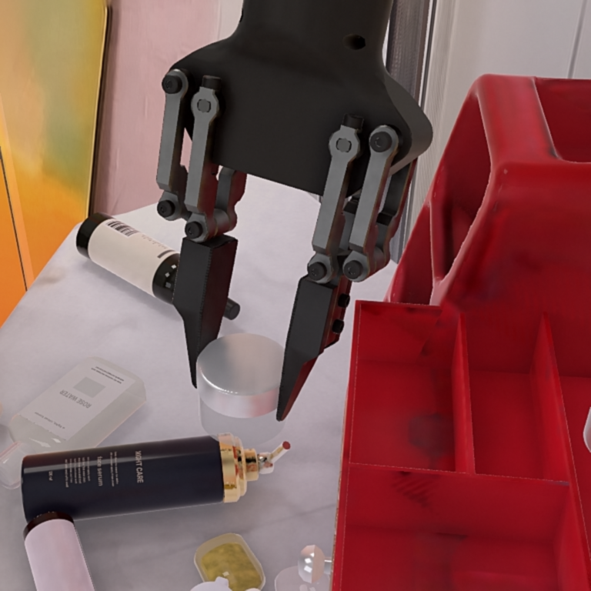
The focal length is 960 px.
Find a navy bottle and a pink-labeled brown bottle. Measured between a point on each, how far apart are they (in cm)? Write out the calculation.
Navy bottle: pixel (95, 479), depth ≈ 56.7 cm
Pink-labeled brown bottle: pixel (51, 542), depth ≈ 54.0 cm
Difference across the image ≈ 3.6 cm
Depth difference = 56.7 − 54.0 = 2.7 cm
Distance = √(difference across the image² + depth difference²) = √(3.6² + 2.7²) = 4.5 cm
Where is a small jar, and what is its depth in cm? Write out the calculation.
Location: (268, 428)
Opposite edges: (199, 416), (280, 432)
Apparent size = √((280 − 199)² + (432 − 416)²) = 83 px
Physical size ≈ 3.2 cm
Depth = focal length × physical size / apparent size = 960 × 3.2 / 83 = 37.0 cm
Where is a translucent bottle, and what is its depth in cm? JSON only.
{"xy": [54, 421], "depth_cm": 62.2}
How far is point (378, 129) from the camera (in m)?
0.304
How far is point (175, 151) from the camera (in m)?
0.336
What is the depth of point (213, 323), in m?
0.368
